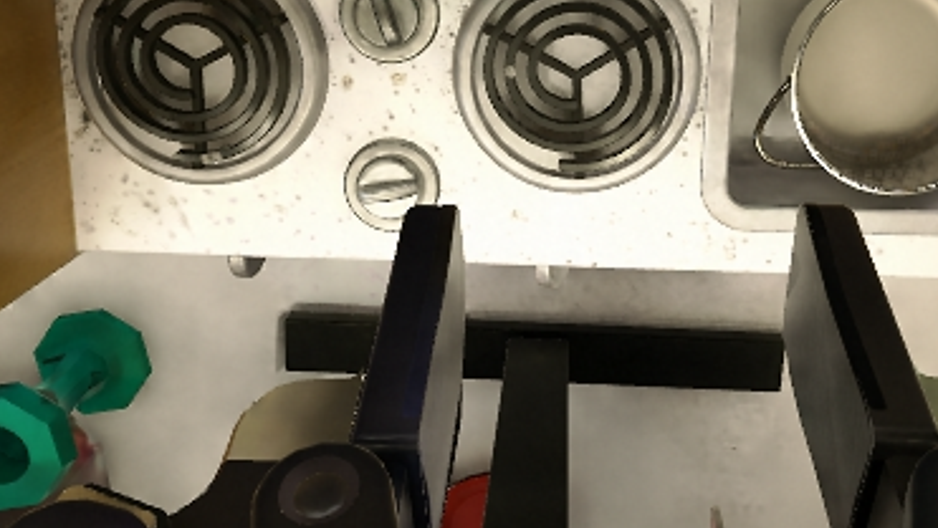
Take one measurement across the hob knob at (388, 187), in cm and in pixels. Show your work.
True size ~ 3.5 cm
Opposite edges: (388, 157), (388, 219)
Size in pixels = 219 - 157 = 62 px
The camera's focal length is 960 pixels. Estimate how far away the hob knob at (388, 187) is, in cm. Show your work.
Distance = focal length * true size / size in pixels = 960 * 3.5 / 62 = 54.2 cm
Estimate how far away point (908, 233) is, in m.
0.545
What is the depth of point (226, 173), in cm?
52.3
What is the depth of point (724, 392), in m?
1.195
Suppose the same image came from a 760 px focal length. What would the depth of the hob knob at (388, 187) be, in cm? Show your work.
Distance = focal length * true size / size in pixels = 760 * 3.5 / 62 = 42.9 cm
